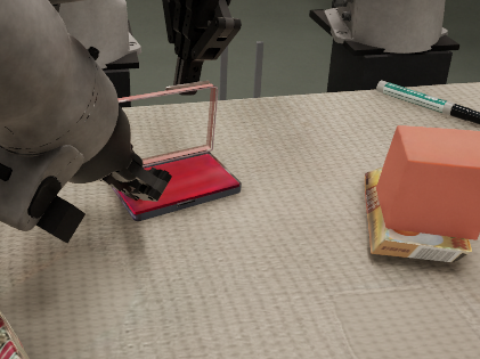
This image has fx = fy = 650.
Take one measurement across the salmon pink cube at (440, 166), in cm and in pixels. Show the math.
Real size ≈ 9.6 cm
Opposite edges: (431, 234), (445, 129)
Size in the image = √((445 - 431)² + (234 - 129)²) = 106 px
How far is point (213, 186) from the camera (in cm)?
65.2
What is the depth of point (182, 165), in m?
0.688
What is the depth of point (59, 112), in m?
0.409
